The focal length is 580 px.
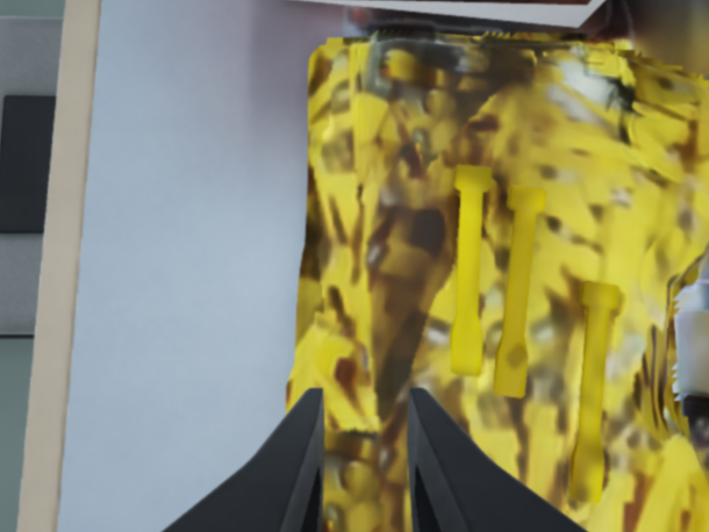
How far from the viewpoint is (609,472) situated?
6.28 inches

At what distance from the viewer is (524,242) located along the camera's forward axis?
166 mm

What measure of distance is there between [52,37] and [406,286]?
0.883m

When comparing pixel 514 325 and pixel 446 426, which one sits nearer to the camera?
pixel 446 426

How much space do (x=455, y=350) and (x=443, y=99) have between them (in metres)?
0.078

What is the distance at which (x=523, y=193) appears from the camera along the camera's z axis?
0.548 feet

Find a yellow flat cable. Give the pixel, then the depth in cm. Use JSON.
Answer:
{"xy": [466, 346], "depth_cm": 16.0}

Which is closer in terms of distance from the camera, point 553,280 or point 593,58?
point 553,280

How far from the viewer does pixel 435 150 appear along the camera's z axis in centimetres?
17.7

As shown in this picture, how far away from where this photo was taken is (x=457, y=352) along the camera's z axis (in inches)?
6.31

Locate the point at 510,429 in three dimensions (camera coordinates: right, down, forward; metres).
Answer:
(0.043, 0.045, 0.159)

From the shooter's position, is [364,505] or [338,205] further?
[338,205]

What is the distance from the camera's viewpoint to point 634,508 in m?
0.158

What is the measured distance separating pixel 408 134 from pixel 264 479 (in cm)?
12.7

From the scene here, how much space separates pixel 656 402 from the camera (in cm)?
17.4

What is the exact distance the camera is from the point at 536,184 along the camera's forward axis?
0.177 metres

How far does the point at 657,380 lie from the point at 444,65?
0.117 m

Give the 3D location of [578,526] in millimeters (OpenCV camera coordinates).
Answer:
(24, 28, 63)
